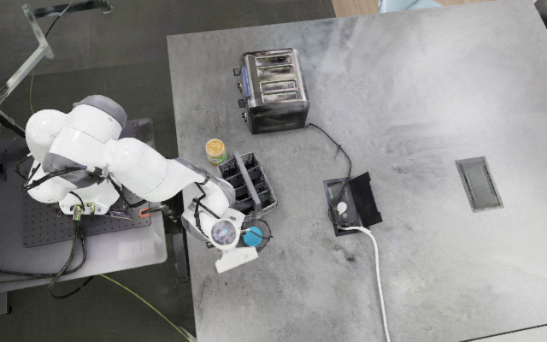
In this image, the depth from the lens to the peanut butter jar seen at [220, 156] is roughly 141 cm.
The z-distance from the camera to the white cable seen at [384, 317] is 134 cm.
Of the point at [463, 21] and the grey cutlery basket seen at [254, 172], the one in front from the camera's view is the grey cutlery basket seen at [254, 172].
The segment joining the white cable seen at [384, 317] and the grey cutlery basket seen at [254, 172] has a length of 70 cm.
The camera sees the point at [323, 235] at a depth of 144 cm.
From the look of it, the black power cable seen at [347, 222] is 146 cm from the camera.
